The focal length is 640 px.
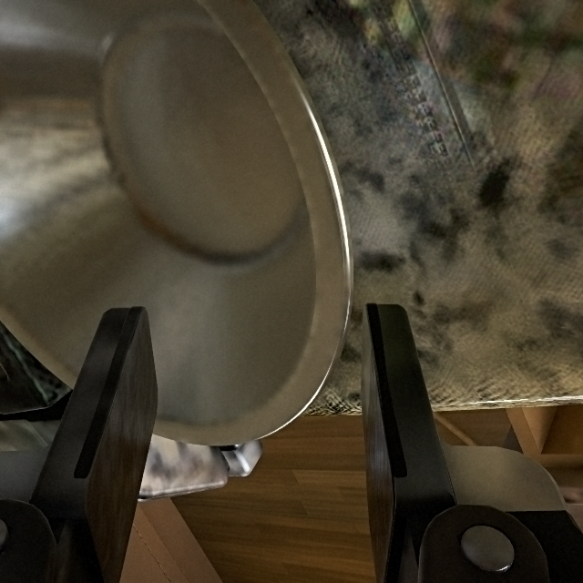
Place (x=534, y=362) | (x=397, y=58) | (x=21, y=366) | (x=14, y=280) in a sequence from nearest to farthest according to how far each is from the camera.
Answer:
(x=397, y=58)
(x=534, y=362)
(x=14, y=280)
(x=21, y=366)

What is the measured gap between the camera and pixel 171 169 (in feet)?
0.645

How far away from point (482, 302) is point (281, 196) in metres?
0.062

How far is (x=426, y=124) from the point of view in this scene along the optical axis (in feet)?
0.487

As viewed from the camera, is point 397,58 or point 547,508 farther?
point 397,58

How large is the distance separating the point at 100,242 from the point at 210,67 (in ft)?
0.229

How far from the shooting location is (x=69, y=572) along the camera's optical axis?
6.8 cm

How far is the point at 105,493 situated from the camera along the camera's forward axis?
0.252 feet

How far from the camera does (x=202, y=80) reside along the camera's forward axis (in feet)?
0.571

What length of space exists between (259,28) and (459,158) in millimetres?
64

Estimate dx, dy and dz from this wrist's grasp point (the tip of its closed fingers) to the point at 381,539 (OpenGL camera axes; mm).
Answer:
(16, -21, 26)

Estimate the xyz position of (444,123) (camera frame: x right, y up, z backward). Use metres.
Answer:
(0.035, 0.038, -0.146)

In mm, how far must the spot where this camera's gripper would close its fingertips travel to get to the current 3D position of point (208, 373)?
80

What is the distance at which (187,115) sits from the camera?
18.3 centimetres

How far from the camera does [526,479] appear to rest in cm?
7.3

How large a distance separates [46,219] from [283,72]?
0.123m

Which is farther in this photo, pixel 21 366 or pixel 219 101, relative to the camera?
pixel 21 366

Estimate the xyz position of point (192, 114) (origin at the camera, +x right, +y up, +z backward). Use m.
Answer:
(-0.028, 0.050, -0.182)

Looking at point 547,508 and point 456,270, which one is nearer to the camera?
point 547,508

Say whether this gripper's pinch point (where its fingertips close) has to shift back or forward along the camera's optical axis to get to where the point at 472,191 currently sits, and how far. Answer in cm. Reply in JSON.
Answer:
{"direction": "forward", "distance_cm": 4.5}

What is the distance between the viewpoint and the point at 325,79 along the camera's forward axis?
15.6 centimetres

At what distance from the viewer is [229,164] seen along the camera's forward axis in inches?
7.23

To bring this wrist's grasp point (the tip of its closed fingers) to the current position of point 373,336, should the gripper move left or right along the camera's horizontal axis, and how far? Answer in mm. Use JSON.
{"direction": "right", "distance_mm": 17}

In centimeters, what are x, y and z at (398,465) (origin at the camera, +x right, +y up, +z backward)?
(1.2, -1.9, -7.1)

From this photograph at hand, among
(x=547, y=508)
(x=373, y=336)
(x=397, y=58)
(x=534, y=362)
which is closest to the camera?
(x=547, y=508)

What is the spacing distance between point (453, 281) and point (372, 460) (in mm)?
87

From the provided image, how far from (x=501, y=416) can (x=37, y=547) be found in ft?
4.530
